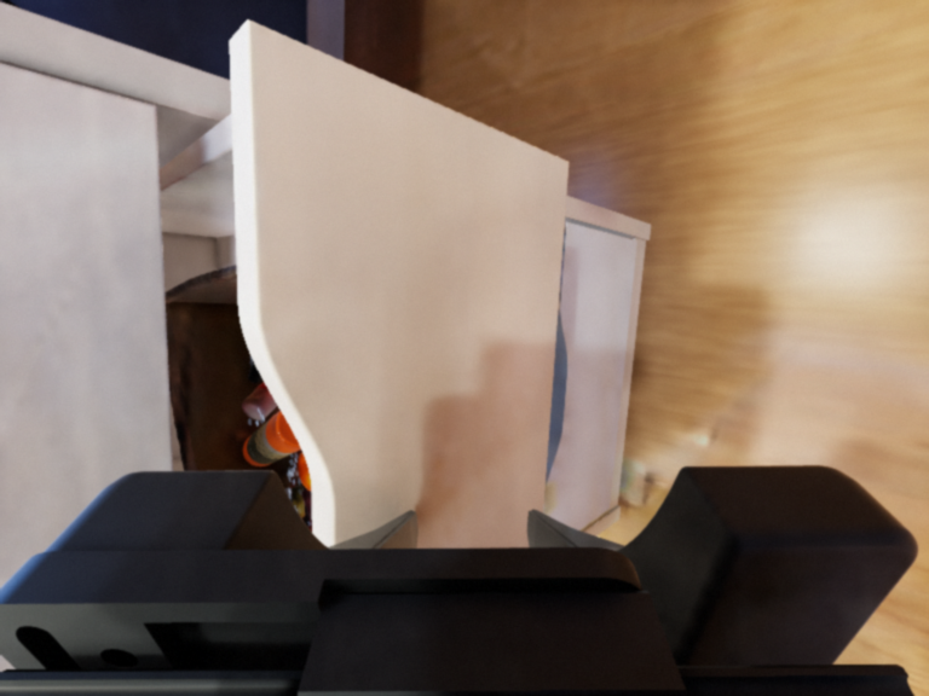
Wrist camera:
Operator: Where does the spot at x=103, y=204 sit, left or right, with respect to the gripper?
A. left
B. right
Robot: A. left
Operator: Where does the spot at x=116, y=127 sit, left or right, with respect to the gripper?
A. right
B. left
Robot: B. left
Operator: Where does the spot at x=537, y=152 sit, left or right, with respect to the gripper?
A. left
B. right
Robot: B. right
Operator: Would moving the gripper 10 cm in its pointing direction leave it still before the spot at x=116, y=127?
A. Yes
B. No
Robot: B. No
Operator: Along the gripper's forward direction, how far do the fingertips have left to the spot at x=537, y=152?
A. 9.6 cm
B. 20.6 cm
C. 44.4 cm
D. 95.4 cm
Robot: A. 9.6 cm
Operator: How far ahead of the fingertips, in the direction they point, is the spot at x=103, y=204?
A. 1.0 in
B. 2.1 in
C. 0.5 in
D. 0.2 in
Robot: B. 2.1 in
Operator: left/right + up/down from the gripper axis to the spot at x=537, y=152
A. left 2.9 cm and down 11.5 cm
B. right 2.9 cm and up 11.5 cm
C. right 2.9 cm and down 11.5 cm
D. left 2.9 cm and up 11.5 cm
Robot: B. right 2.9 cm and up 11.5 cm
